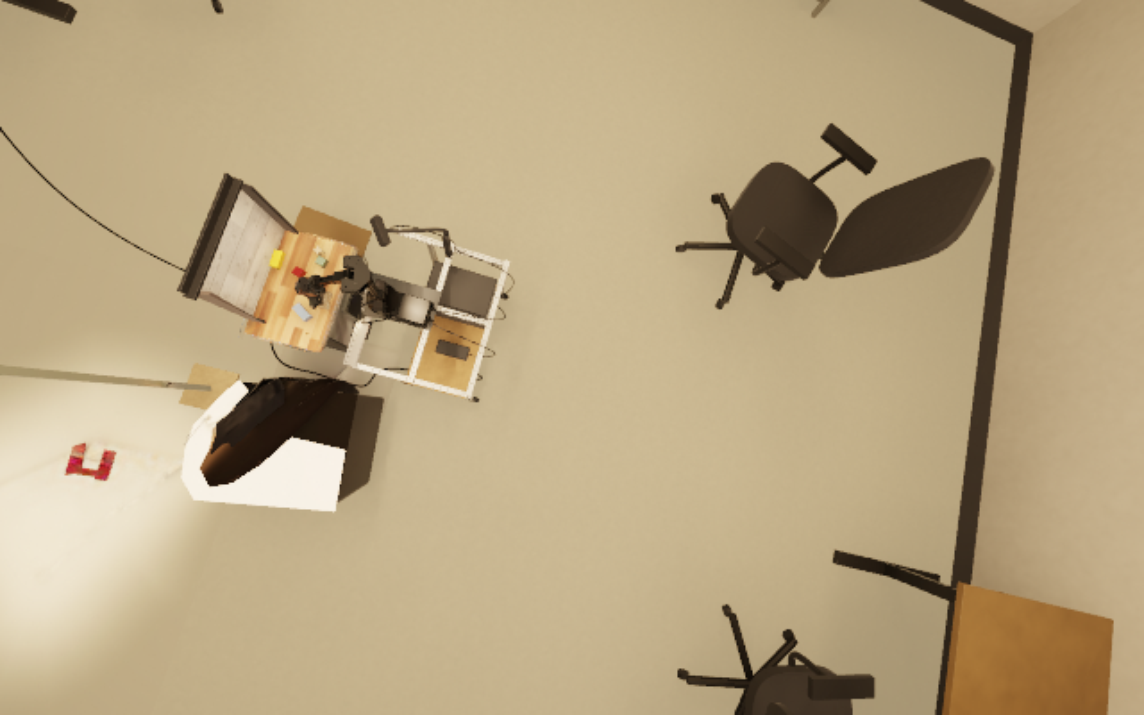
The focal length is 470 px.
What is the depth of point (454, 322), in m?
2.104
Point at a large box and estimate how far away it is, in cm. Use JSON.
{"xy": [333, 433], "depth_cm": 167.1}
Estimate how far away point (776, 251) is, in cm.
185.9
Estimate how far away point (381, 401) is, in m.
2.126
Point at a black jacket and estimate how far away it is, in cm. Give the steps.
Position in the image: (265, 435)
Edges: (248, 390), (286, 441)
Apparent size = √((286 - 248)² + (441 - 390)²) = 64 px
True size ≈ 21.6 cm
Depth = focal length · true size / apparent size = 470 · 21.6 / 64 = 158.6 cm
